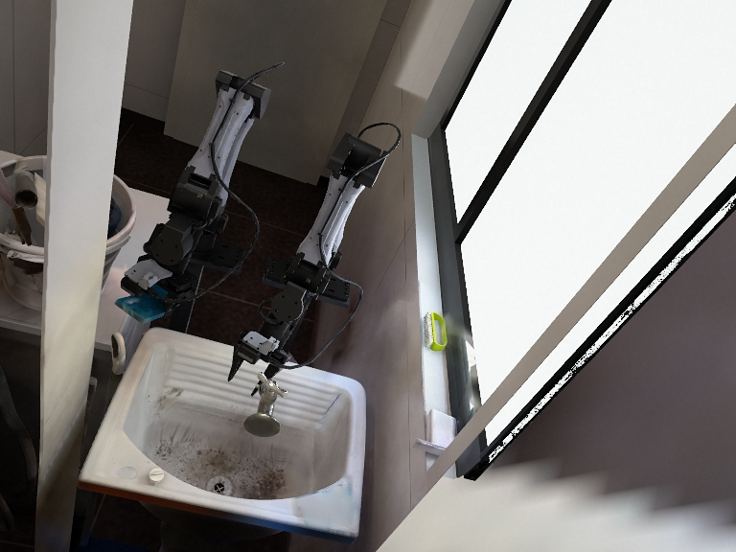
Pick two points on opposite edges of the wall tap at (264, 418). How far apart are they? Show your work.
Real size ≈ 6.7 cm
Endpoints: (256, 435), (276, 396)
Size in the image = √((276 − 256)² + (435 − 396)²) = 44 px
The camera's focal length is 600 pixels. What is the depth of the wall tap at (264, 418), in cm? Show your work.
Depth = focal length × real size / size in the image = 600 × 6.7 / 44 = 91.4 cm
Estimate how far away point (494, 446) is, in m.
1.002
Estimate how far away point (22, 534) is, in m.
1.751
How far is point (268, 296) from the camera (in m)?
2.807
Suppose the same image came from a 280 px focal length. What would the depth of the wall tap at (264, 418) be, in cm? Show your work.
Depth = focal length × real size / size in the image = 280 × 6.7 / 44 = 42.6 cm
